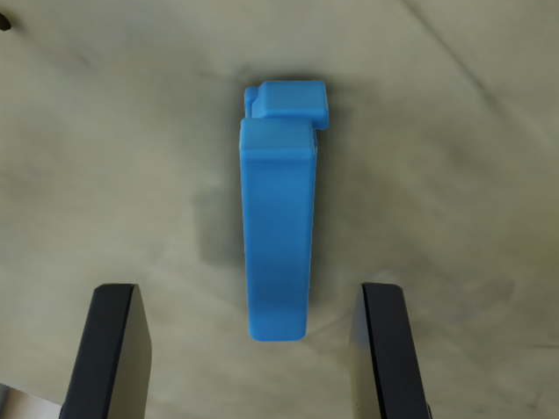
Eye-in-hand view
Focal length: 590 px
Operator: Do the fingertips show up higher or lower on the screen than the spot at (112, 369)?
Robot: In the picture, the fingertips appear higher than the spot at (112, 369).
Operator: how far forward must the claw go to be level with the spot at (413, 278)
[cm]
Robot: Something like 1.9 cm.
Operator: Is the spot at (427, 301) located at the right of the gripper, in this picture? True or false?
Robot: true
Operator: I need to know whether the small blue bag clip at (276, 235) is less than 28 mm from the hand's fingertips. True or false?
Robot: true
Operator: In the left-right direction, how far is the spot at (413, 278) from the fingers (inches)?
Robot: Roughly 1.3 in to the right for the spot at (413, 278).
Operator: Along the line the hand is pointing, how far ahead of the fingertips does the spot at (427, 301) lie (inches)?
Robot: Around 0.8 in to go.
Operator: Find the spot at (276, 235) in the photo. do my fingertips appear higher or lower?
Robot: The fingertips are lower in the photo.
